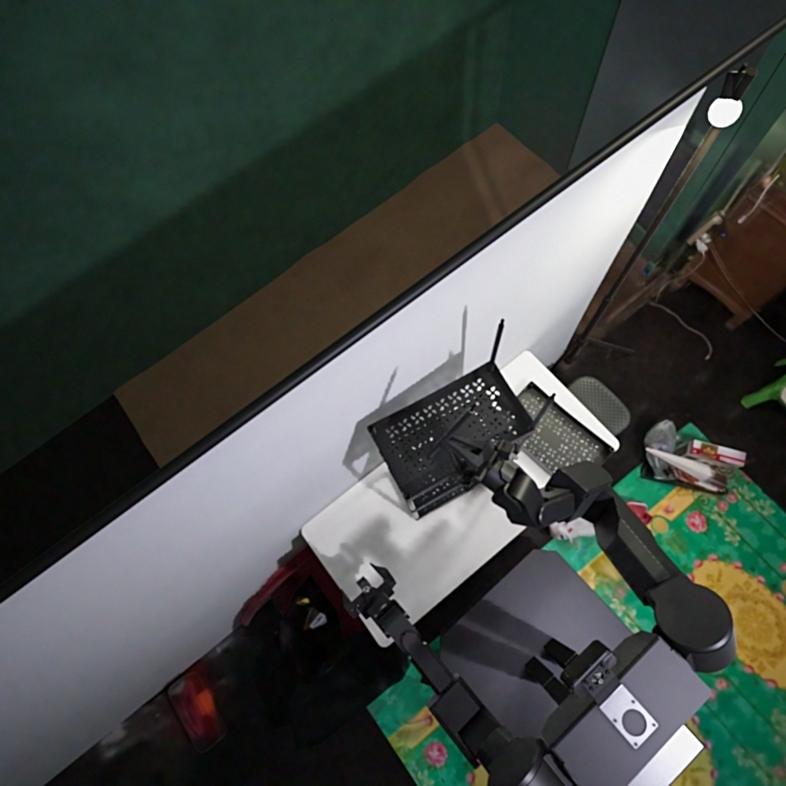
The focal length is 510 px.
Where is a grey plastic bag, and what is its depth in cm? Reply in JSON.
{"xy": [665, 443], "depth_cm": 216.0}
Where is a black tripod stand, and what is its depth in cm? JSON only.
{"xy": [601, 308], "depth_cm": 186.6}
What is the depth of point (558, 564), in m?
1.955
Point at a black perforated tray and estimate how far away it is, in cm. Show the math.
Location: (552, 437)
Endpoints: (546, 473), (584, 425)
Apparent size = sqrt((584 - 546)^2 + (473 - 425)^2) = 61 px
Physical size: about 19.8 cm
Distance = focal length * physical size / apparent size = 510 * 19.8 / 61 = 165.5 cm
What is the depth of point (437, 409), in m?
1.219
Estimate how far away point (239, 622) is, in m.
2.151
